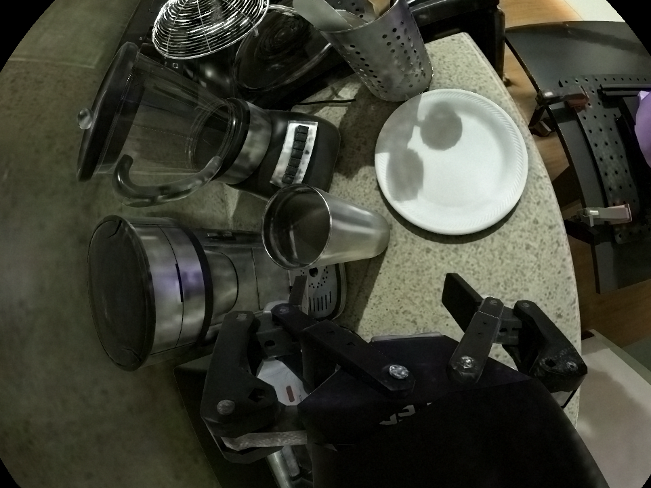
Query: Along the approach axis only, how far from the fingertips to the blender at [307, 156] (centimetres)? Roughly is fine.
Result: 24
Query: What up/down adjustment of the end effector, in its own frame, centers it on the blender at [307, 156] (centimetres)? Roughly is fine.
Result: 9 up
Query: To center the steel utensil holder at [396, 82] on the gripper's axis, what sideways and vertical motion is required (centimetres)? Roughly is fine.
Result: 7 right / 20 up
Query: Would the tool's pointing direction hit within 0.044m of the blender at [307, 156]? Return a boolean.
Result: False
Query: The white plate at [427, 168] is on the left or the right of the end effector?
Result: right
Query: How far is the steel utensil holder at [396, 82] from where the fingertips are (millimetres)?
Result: 306
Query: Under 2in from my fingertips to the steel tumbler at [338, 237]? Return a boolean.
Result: False
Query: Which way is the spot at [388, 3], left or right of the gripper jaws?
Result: right
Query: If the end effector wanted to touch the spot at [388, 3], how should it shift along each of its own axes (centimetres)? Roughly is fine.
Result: 3 right / 26 up / 11 forward
